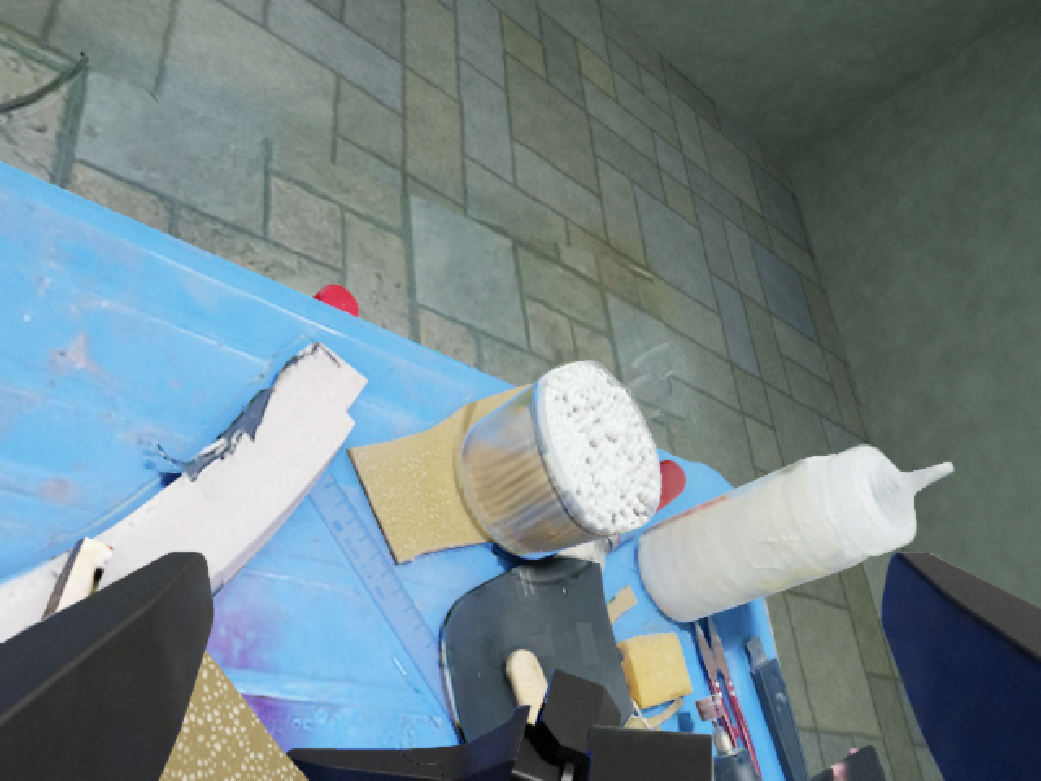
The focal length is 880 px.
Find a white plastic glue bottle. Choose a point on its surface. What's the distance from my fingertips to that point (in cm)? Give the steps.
Where the fingertips would meet: at (548, 589), depth ≈ 11.1 cm
White plastic glue bottle: at (727, 544), depth ≈ 52.3 cm
Forward = object depth - fingertip depth = 52.3 - 11.1 = 41.2 cm
Right of the fingertips ≈ 12.0 cm
Down from the fingertips ≈ 6.6 cm
Distance = √(forward² + right² + down²) = √(41.2² + 12.0² + 6.6²) = 43.4 cm
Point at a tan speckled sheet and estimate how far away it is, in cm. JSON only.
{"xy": [428, 510], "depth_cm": 45.6}
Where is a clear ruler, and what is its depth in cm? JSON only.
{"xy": [379, 573], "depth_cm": 41.8}
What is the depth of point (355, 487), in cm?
43.3
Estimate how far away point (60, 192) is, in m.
0.391
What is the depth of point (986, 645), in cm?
8.8
